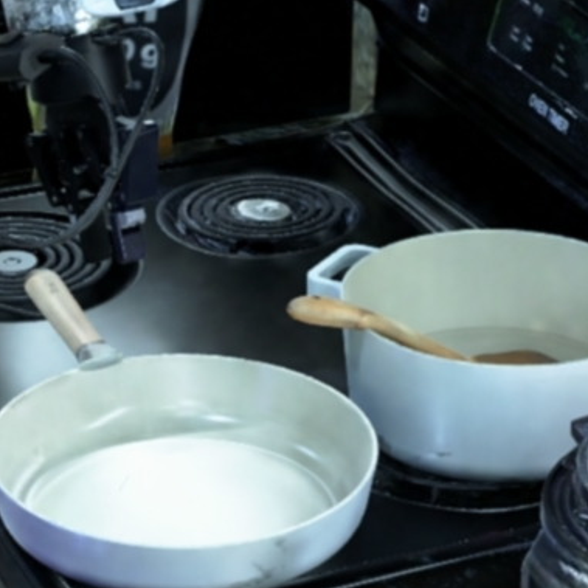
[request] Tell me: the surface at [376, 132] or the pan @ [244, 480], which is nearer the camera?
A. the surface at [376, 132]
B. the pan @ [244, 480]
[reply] B
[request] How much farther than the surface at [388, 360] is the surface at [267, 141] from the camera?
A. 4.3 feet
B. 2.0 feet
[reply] B
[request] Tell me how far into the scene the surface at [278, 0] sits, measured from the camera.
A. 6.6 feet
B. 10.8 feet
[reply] B
